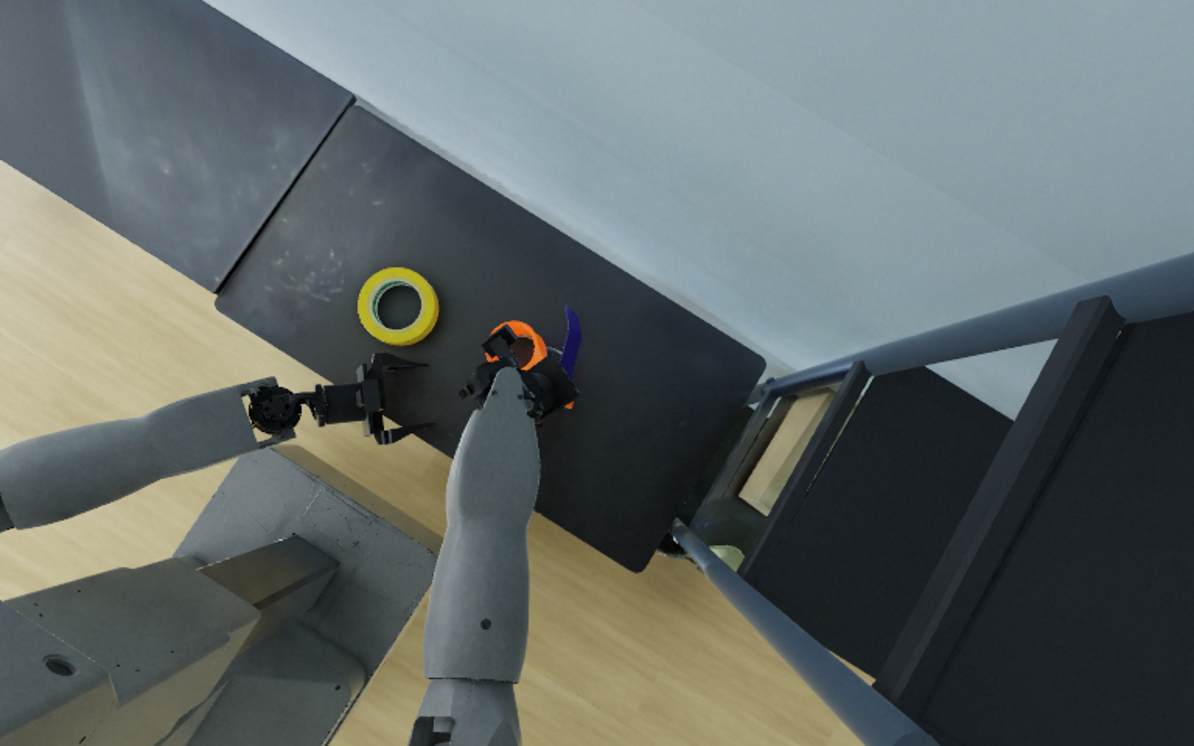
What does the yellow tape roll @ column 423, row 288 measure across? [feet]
Around 0.4ft.
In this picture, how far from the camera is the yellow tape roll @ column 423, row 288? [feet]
Around 3.9ft.
